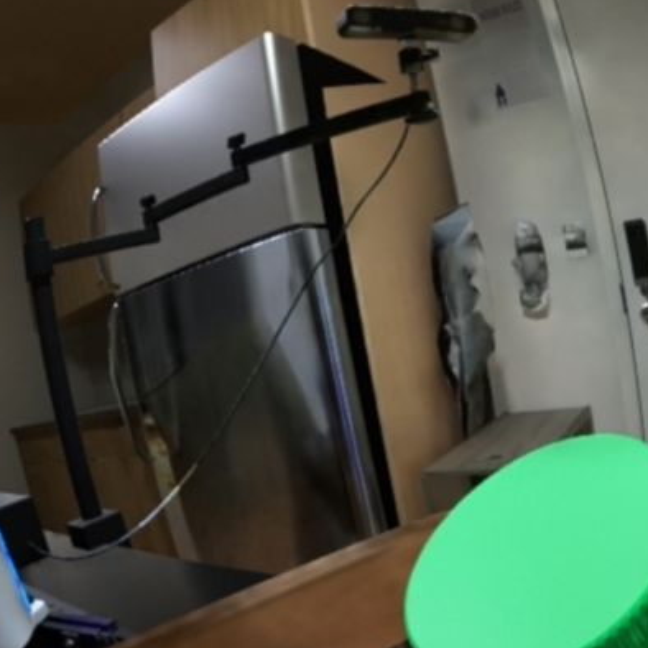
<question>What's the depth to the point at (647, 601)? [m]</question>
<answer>0.07</answer>
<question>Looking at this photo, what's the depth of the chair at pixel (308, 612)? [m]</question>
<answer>0.25</answer>
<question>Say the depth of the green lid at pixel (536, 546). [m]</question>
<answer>0.09</answer>
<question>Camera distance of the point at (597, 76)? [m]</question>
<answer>1.56</answer>
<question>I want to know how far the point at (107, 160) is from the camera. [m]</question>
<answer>1.63</answer>
